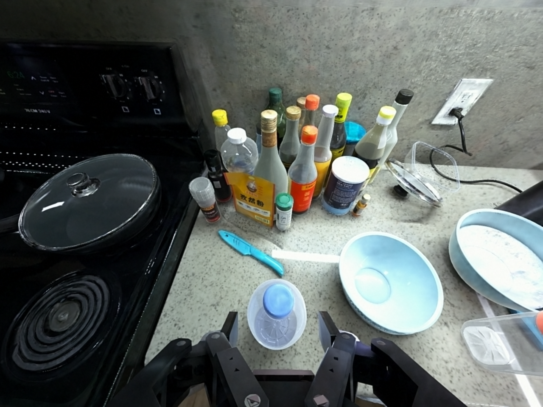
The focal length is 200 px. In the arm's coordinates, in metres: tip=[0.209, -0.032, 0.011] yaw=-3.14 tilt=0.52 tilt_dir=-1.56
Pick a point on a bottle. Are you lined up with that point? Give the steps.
Bottle: pixel (373, 137)
Where the gripper would land: (277, 325)
Offset right in the image ≈ 0.222 m
Offset up in the image ≈ 0.361 m
Image right, in the arm's axes = (cos(yaw), sin(yaw)) = (cos(-3.14), sin(-3.14)) = (-1.000, -0.002)
Image up, in the arm's axes = (-sin(yaw), cos(yaw)) = (0.002, -1.000)
Move = offset right × image right + offset up × image up = 0.222 × (-1.000, -0.002) + 0.361 × (0.002, -1.000) = (-0.221, -0.361) m
Target = tip + move = (0.209, -0.032) + (-0.221, -0.361) = (-0.012, -0.393) m
Length of the move = √((-0.221)² + (-0.361)²) = 0.423 m
Lined up (within 0.02 m)? 0.423 ≥ 0.02, so no
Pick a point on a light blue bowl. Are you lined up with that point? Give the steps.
Light blue bowl: pixel (391, 272)
Where the gripper would land: (277, 325)
Offset right in the image ≈ 0.261 m
Offset up in the image ≈ 0.117 m
Image right, in the arm's axes = (cos(yaw), sin(yaw)) = (cos(-3.14), sin(-3.14)) = (-1.000, -0.002)
Image up, in the arm's axes = (-sin(yaw), cos(yaw)) = (0.002, -1.000)
Move = offset right × image right + offset up × image up = 0.261 × (-1.000, -0.002) + 0.117 × (0.002, -1.000) = (-0.261, -0.118) m
Target = tip + move = (0.209, -0.032) + (-0.261, -0.118) = (-0.052, -0.150) m
Length of the move = √((-0.261)² + (-0.118)²) = 0.286 m
Lined up (within 0.02 m)? 0.286 ≥ 0.02, so no
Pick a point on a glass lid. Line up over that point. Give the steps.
Glass lid: pixel (122, 193)
Where the gripper would land: (277, 325)
Offset right in the image ≈ -0.321 m
Offset up in the image ≈ 0.245 m
Image right, in the arm's axes = (cos(yaw), sin(yaw)) = (cos(-3.14), sin(-3.14)) = (-1.000, -0.002)
Image up, in the arm's axes = (-sin(yaw), cos(yaw)) = (0.002, -1.000)
Move = offset right × image right + offset up × image up = -0.321 × (-1.000, -0.002) + 0.245 × (0.002, -1.000) = (0.321, -0.244) m
Target = tip + move = (0.209, -0.032) + (0.321, -0.244) = (0.530, -0.276) m
Length of the move = √(0.321² + (-0.244)²) = 0.403 m
Lined up before the move (within 0.02 m)? 0.403 ≥ 0.02, so no
